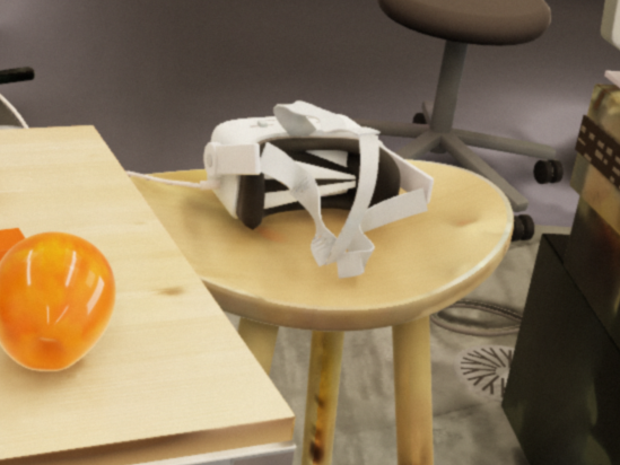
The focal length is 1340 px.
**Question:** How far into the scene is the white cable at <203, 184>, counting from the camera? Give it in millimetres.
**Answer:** 1291

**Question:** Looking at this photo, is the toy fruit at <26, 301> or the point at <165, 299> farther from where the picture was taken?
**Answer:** point at <165, 299>

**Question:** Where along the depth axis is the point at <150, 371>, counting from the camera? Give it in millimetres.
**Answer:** 844

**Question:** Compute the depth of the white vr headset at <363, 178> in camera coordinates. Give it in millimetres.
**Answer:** 1158

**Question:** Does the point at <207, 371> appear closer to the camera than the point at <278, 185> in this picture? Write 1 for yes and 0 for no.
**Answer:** 1

